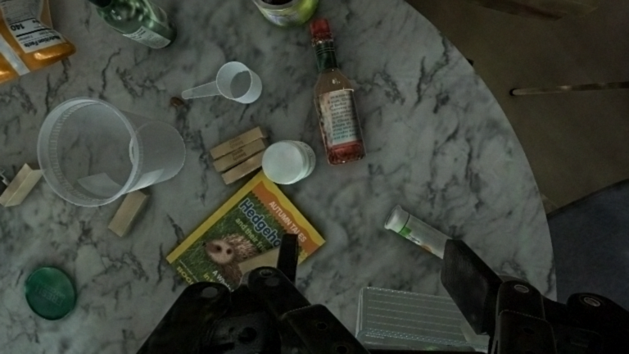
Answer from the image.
The green disc located at (46, 283) sits 21.8 inches from the camera.
The red sauce bottle located at (341, 90) and the plastic container located at (128, 147) differ in depth, and the closer of them is the red sauce bottle.
Straight-line distance, the red sauce bottle located at (341, 90) to the green disc located at (46, 283): 20.9 inches.
